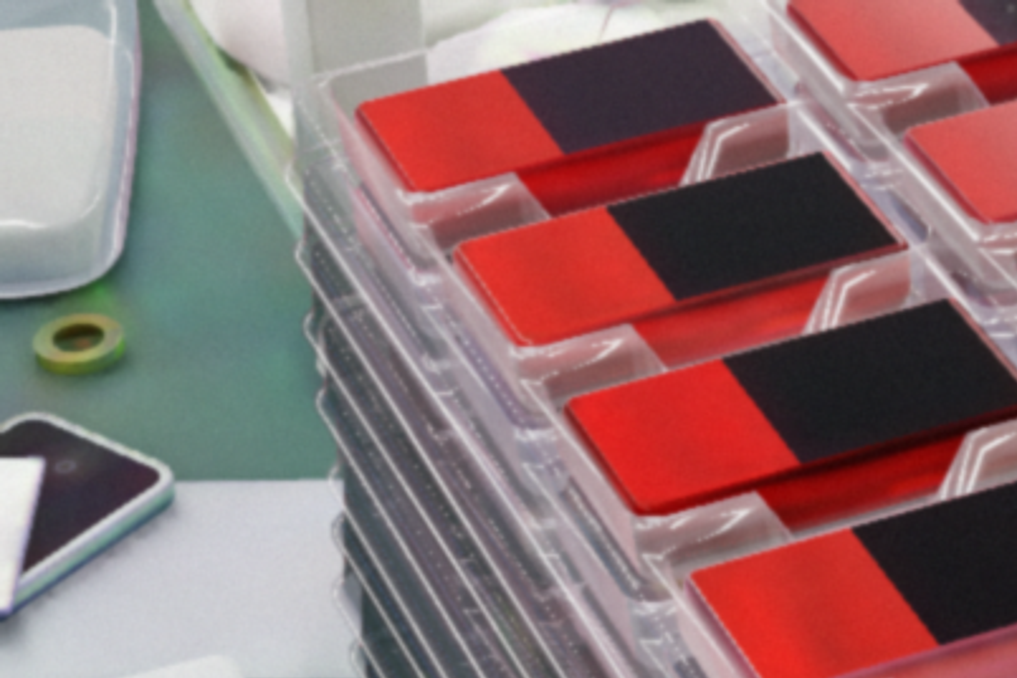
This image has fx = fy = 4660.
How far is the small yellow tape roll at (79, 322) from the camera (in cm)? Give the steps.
Real size ≈ 3.3 cm
Edge pixels: (33, 345), (125, 345)
Size in the image = 125 - 33 = 92 px
Distance = focal length · real size / size in the image = 4660 · 3.3 / 92 = 167.2 cm
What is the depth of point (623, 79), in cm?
133.8
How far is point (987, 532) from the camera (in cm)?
114.6
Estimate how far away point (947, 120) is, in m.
1.310
